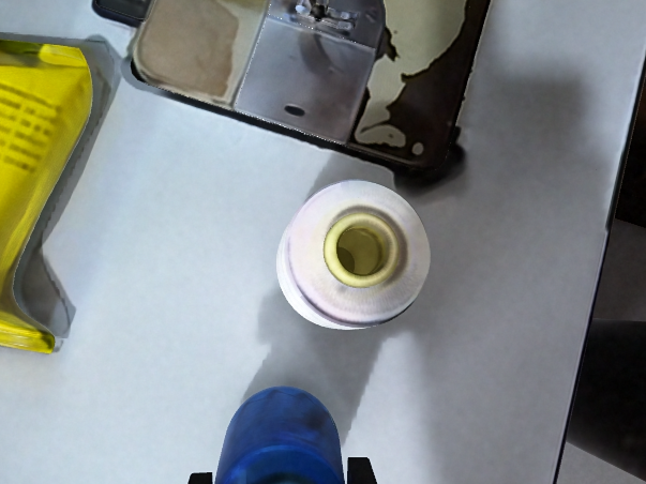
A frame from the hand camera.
The range from the camera to the white thread cone at (312, 268) is 179 millimeters.
Between the point at (171, 91) and the sewing machine slide plate at (276, 89), the distance is 56 millimeters.
From the point at (43, 105) to the point at (610, 479) it is 808 millimeters.
Comparing the point at (171, 91) and the point at (43, 105), the smaller distance from the camera belongs to the point at (43, 105).
Relative to the camera, the point at (344, 50) sits at a depth of 297 millimeters.
The estimated distance from the white thread cone at (312, 268) to the point at (344, 50) is 164 millimeters.
From where the picture was taken, the point at (27, 316) is about 265 millimeters away.
When the sewing machine slide plate at (276, 89) and the point at (590, 366) are compared by camera distance, the farther is the point at (590, 366).
